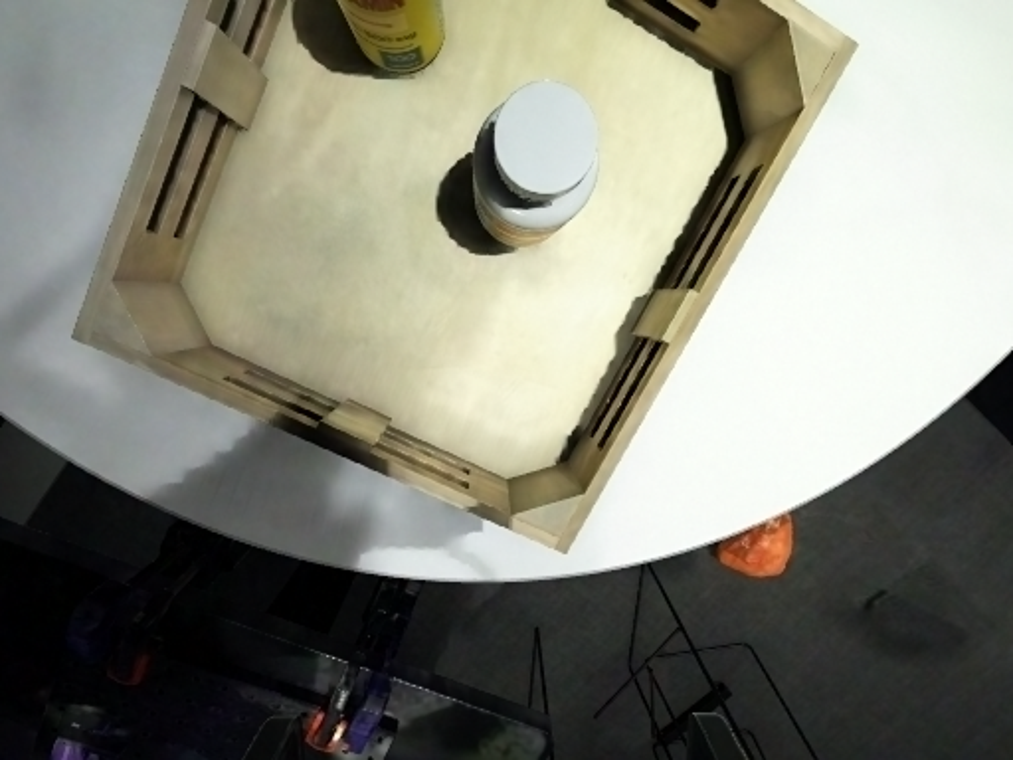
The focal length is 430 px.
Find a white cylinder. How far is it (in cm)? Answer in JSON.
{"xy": [554, 129], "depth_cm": 16.4}
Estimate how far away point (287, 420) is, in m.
0.23
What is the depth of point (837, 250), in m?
0.29
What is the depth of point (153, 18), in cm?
24.0
